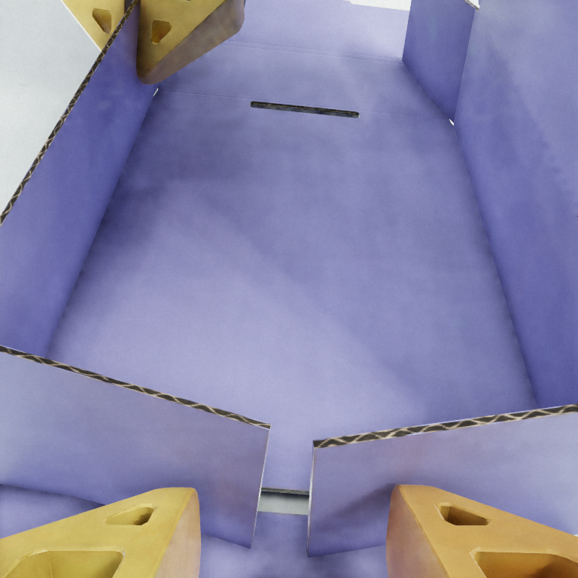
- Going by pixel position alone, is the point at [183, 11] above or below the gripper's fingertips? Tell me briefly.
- In the image, the point at [183, 11] is above the gripper's fingertips.
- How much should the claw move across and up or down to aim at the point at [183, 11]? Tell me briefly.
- Approximately 0.031 m to the left and 0.063 m up.
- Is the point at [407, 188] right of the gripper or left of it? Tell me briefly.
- Right, judging by the image.
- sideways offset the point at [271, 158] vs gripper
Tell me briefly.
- Just about 0.007 m to the left.
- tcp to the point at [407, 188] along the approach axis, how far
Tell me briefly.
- About 0.111 m along the axis.
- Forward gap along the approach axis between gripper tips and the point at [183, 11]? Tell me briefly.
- The point at [183, 11]: 0.120 m.
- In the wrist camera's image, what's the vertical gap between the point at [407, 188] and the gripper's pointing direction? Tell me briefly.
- The point at [407, 188] is 0.016 m up.
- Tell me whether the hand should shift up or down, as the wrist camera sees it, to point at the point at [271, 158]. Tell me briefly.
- Up, in the camera frame.
